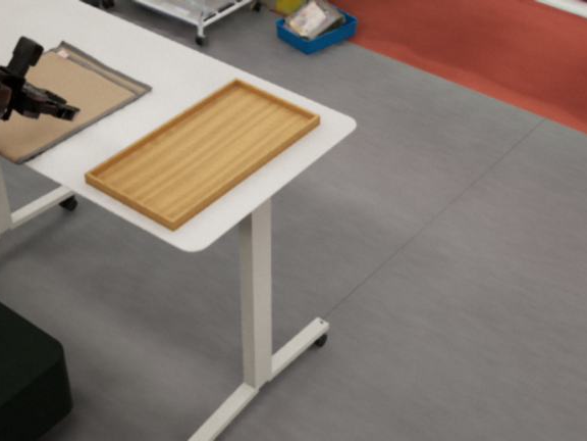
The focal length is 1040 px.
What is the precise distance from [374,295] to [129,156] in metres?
1.084

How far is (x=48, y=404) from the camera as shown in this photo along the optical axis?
253.9cm

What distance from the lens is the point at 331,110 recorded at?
2500 mm

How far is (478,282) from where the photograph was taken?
3.202 m

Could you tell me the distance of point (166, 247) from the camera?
3316 mm

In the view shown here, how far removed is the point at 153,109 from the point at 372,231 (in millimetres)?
1113

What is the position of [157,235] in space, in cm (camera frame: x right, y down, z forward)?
(-27.9, 3.0, 214.5)

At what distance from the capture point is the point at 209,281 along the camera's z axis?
10.484ft

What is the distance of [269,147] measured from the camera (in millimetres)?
2369

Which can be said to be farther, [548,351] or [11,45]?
[548,351]

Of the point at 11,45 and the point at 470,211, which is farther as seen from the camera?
the point at 470,211

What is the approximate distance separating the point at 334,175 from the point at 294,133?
49.18 inches

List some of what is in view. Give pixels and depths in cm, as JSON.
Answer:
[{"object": "wooden tray", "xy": [131, 202], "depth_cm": 219.7}, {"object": "blue bin", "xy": [307, 48], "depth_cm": 423.1}]

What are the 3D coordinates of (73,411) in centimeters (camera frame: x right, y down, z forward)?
(-58.4, 50.9, 279.3)

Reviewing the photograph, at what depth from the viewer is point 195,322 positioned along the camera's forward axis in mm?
3058

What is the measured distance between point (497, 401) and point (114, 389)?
1.047m

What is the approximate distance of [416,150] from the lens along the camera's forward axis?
3.744m
